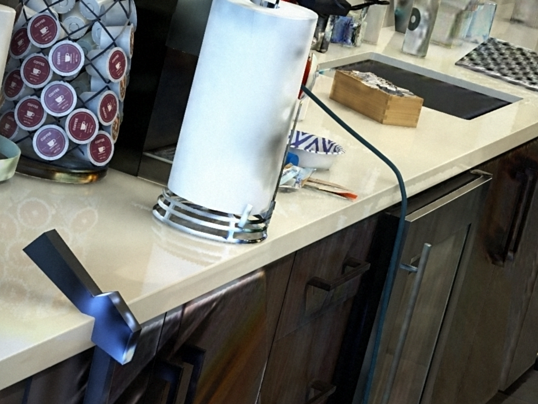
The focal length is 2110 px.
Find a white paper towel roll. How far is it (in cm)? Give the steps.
Location: (261, 75)
Endpoints: (190, 91), (293, 116)
Size in the image = sqrt((293 - 190)^2 + (116 - 91)^2) = 106 px
Physical size ≈ 14.7 cm
Distance from the camera = focal length * physical size / size in the image = 2110 * 14.7 / 106 = 292.6 cm
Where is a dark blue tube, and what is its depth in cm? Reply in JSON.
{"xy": [385, 300], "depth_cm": 363.2}
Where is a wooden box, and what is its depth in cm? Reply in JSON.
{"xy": [389, 112], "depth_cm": 412.1}
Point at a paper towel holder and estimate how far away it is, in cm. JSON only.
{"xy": [234, 218], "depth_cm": 293.9}
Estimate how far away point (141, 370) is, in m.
2.689
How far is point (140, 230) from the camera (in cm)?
288.4
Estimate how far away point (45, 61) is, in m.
2.993
